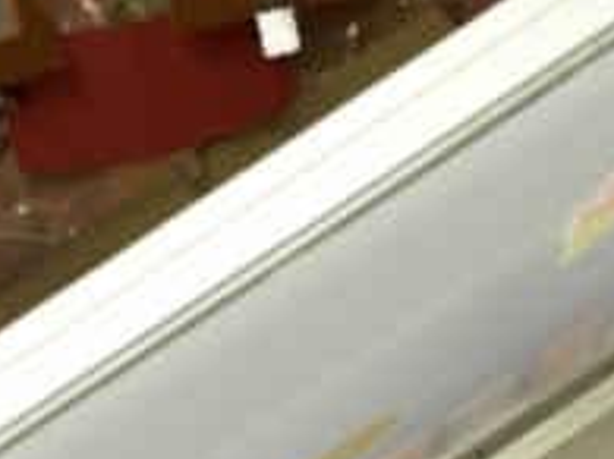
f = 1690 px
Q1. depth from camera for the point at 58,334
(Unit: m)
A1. ~0.61 m.

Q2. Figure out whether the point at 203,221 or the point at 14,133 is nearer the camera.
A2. The point at 203,221.

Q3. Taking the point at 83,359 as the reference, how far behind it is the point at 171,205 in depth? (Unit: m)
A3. ~0.84 m.

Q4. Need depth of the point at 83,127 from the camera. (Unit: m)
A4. ~1.43 m.

